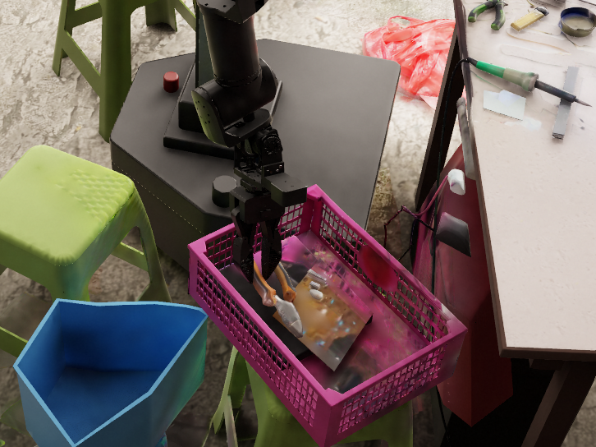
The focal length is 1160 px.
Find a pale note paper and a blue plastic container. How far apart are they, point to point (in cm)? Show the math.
Pale note paper: pixel (495, 103), depth ~ 194.8 cm
Blue plastic container: pixel (138, 379), depth ~ 232.0 cm
Difference in the image plane ~ 78.7 cm
Depth difference = 232.0 - 194.8 = 37.2 cm
Straight-line distance = sqrt(difference in the image plane**2 + depth difference**2) = sqrt(78.7**2 + 37.2**2) = 87.0 cm
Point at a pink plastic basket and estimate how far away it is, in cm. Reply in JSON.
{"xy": [366, 375], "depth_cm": 198.8}
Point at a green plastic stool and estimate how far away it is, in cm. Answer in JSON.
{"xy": [63, 223], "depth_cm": 226.6}
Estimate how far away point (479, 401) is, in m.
2.11
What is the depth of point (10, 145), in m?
3.01
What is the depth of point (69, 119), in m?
3.07
